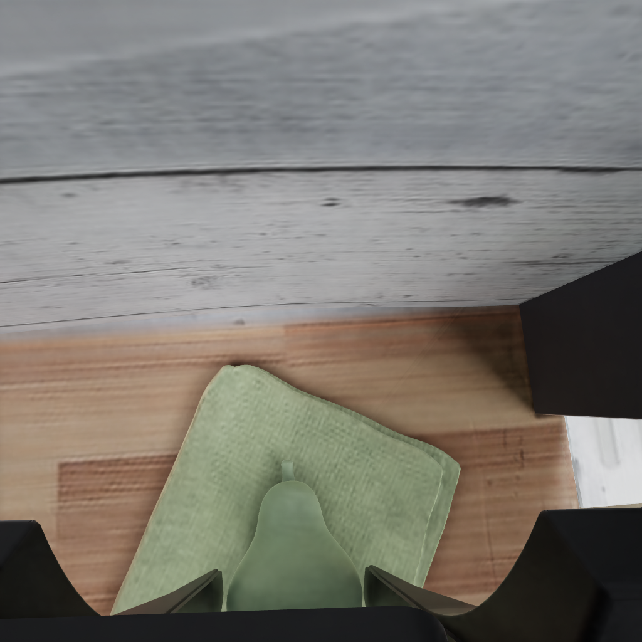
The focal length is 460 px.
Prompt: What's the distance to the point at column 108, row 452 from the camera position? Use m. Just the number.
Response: 0.178

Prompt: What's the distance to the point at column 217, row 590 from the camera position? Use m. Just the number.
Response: 0.135

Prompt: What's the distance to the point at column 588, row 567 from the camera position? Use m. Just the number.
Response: 0.044

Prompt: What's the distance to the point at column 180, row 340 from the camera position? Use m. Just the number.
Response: 0.187

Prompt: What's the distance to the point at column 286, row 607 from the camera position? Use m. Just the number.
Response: 0.127

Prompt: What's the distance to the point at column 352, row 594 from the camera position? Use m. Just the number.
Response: 0.136

